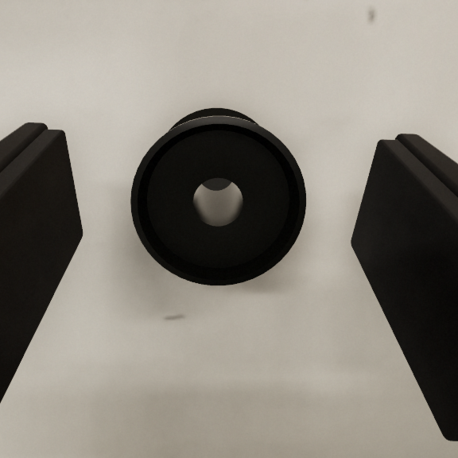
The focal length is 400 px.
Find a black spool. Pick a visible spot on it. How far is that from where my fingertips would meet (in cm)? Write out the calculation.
Where the fingertips would meet: pixel (218, 190), depth ≈ 7.5 cm
Black spool: pixel (168, 230), depth ≈ 7.5 cm
Ahead = object depth - fingertip depth = 7.5 - 7.5 = 0.0 cm
Right of the fingertips ≈ -1.0 cm
Down from the fingertips ≈ 0.7 cm
Straight-line distance = √(ahead² + right² + down²) = √(0.0² + (-1.0)² + 0.7²) = 1.2 cm
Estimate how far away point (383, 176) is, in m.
0.07
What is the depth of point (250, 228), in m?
0.07
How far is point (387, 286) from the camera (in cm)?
6.3
